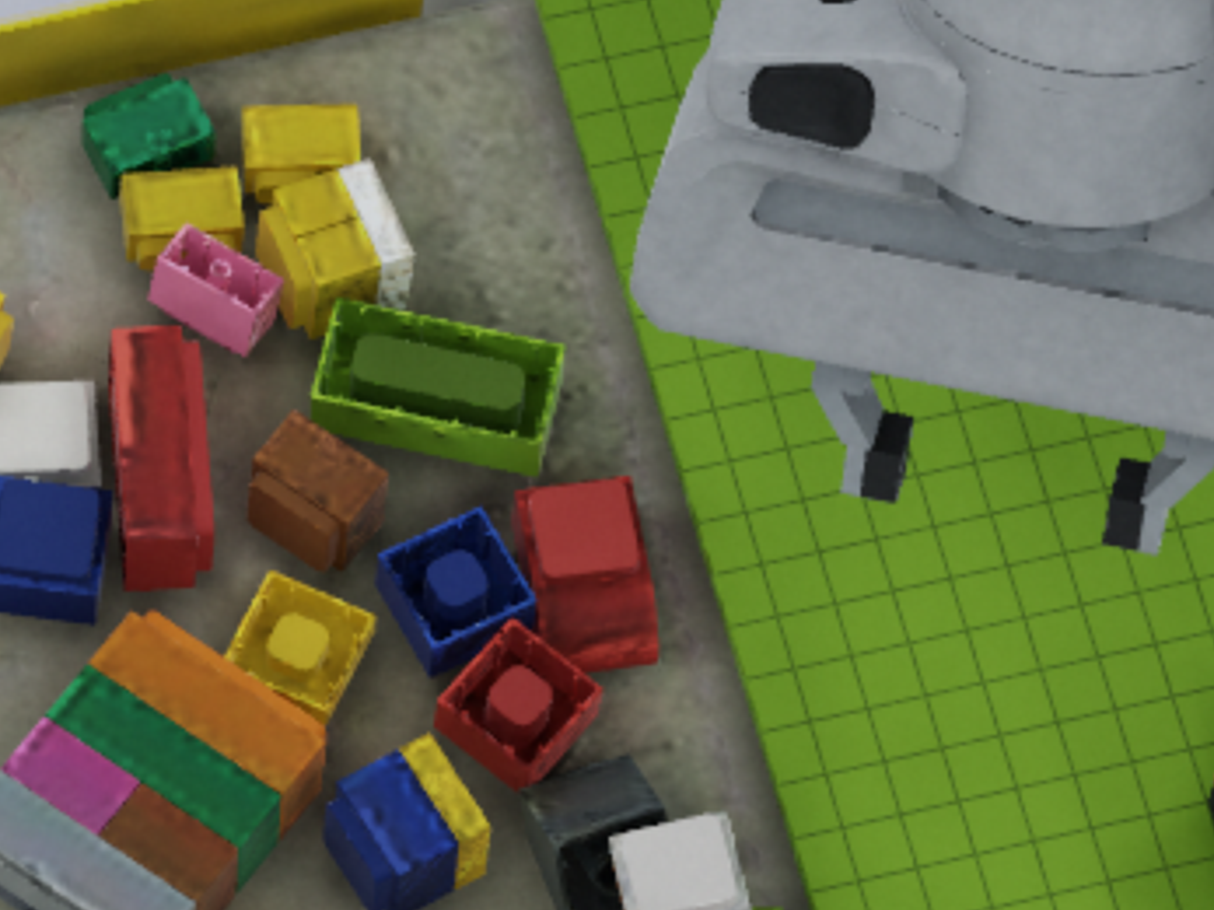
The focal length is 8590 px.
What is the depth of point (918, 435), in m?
2.346
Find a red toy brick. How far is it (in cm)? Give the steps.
Position in the image: (565, 547)
Edge pixels: (567, 483), (605, 671)
Span in the image = √((605 - 567)² + (671 - 483)²) = 192 px
True span ≈ 5.2 cm
Distance = focal length × true span / span in the image = 8590 × 5.2 / 192 = 232.6 cm
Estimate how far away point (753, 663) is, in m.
2.313
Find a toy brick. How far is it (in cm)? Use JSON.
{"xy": [337, 246], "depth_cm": 232.8}
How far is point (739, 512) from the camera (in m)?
2.331
